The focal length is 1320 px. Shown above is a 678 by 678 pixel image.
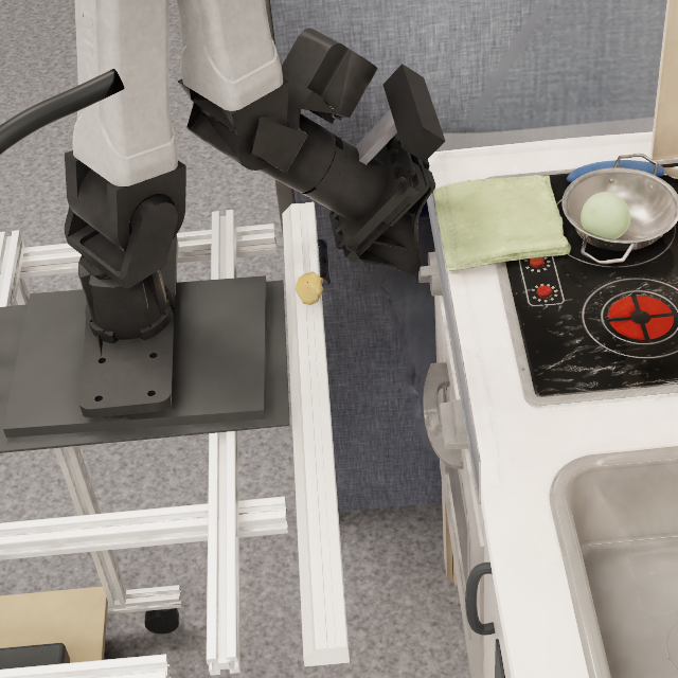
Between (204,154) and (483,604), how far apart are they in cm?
137.2

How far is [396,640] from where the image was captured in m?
1.598

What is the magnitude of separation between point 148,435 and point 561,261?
37.4 cm

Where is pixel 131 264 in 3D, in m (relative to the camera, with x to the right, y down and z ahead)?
(-0.152, -0.055, 0.969)

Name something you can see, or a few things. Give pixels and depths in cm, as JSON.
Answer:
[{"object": "silver metal pan", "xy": [644, 206], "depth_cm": 113.2}, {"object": "green towel", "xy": [520, 209], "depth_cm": 114.1}]

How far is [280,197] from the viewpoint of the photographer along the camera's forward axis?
4.443 ft

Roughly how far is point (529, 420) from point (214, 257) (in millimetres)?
321

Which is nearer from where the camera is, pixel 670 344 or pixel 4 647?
pixel 670 344

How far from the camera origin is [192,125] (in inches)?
41.05

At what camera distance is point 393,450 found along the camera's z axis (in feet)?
5.421

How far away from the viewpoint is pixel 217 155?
2314mm

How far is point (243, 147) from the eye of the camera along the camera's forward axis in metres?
1.004

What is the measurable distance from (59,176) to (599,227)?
55.77 inches

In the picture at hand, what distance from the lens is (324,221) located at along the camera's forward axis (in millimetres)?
1383

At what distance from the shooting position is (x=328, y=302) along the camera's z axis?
1466 millimetres

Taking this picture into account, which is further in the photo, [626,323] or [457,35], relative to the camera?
[457,35]

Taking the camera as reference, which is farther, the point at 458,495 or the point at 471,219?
the point at 458,495

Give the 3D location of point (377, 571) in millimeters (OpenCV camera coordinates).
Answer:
(49, 295, 1671)
